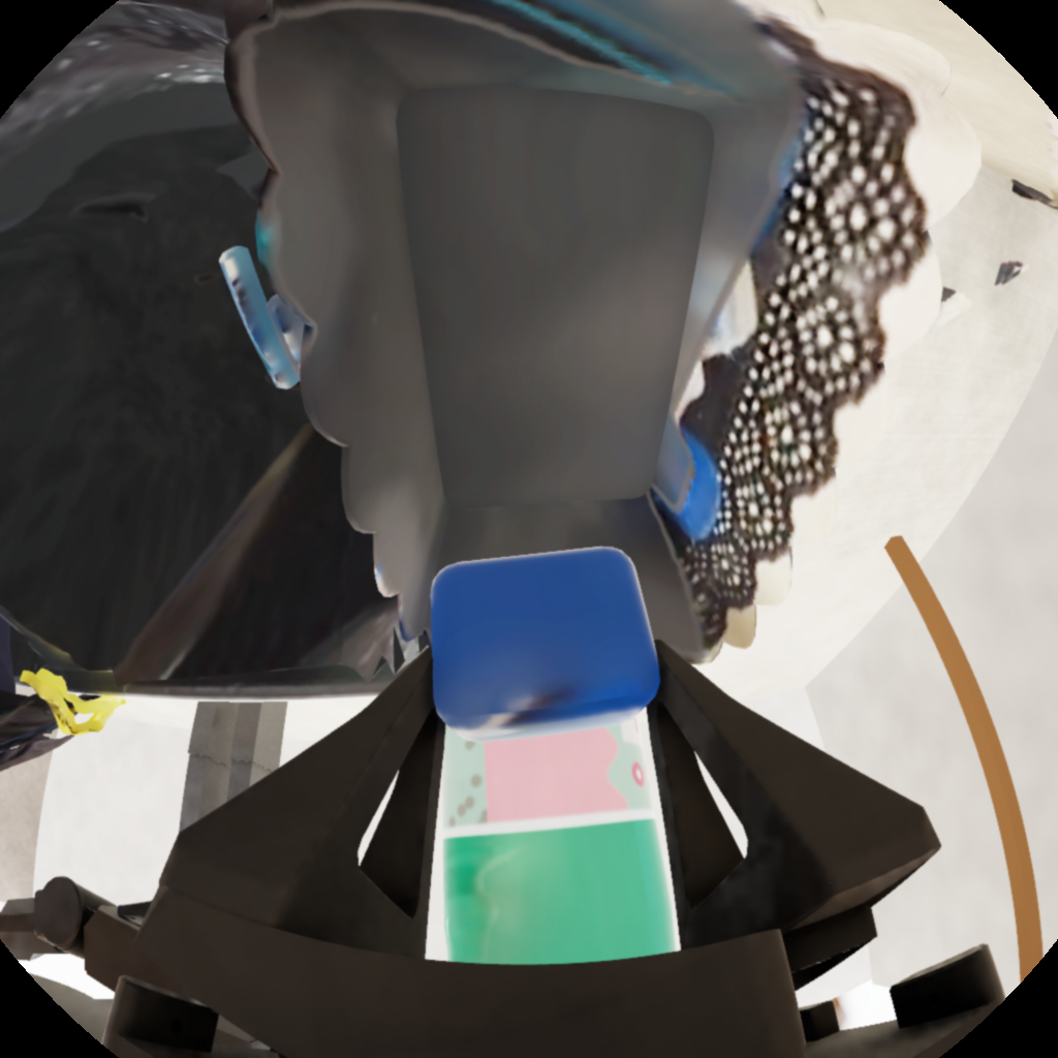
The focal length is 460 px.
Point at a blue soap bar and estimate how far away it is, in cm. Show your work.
Position in the image: (512, 656)
Endpoints: (432, 656), (651, 632)
Size in pixels = √((651 - 432)² + (656 - 632)²) = 220 px
Physical size ≈ 4.9 cm
Distance from the camera = focal length × physical size / size in pixels = 460 × 4.9 / 220 = 10.2 cm
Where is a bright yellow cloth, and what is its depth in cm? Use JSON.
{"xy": [65, 721], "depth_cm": 24.0}
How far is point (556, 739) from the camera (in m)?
0.147
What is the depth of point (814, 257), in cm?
7.8
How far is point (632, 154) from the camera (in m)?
0.093
